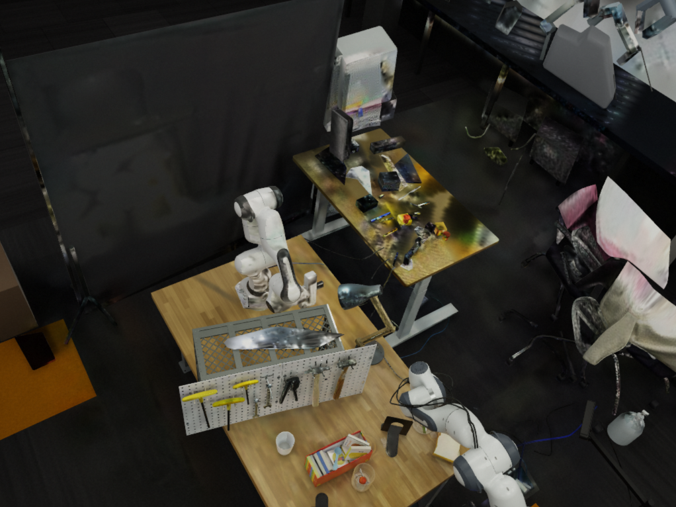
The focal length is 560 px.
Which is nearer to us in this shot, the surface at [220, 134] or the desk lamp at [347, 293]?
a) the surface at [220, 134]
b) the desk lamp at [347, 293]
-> b)
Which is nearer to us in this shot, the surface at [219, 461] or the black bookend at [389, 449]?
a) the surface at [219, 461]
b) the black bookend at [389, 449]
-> b)
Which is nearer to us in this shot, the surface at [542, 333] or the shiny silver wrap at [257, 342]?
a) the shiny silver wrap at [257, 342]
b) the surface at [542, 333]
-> a)
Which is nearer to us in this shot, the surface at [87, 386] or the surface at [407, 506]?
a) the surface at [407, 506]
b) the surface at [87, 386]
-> a)
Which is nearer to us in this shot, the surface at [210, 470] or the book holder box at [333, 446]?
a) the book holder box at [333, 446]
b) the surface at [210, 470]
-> a)
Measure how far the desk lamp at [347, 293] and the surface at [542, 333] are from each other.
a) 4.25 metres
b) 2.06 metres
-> b)
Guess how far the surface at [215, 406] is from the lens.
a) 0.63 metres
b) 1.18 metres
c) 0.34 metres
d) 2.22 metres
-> d)
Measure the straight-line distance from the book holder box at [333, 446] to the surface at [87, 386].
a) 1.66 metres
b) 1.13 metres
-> a)
